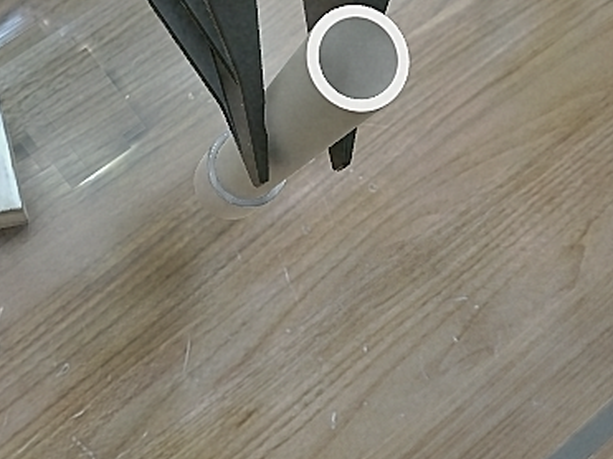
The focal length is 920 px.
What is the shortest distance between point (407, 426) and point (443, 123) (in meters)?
0.173

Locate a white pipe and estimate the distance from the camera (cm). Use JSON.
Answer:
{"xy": [326, 109], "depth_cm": 23.7}

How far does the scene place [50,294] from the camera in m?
0.471

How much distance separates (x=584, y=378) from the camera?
53.2 centimetres

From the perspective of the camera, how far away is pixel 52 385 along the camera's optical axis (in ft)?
1.524

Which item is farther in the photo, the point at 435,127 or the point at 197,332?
the point at 435,127

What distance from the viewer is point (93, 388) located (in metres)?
0.469

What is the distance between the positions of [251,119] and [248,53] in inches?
0.84

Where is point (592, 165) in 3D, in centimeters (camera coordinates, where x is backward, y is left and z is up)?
(-55.0, -16.8, 3.7)

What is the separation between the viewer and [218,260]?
49.3 centimetres

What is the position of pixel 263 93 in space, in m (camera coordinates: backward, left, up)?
(-0.277, 0.013, 0.040)

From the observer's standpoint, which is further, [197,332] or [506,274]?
[506,274]

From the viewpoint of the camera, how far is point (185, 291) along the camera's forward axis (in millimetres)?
487

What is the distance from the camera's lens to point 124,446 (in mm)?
468

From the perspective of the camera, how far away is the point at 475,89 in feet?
1.770

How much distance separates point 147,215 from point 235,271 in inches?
2.17

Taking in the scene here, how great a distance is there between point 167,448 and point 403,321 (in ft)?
0.483
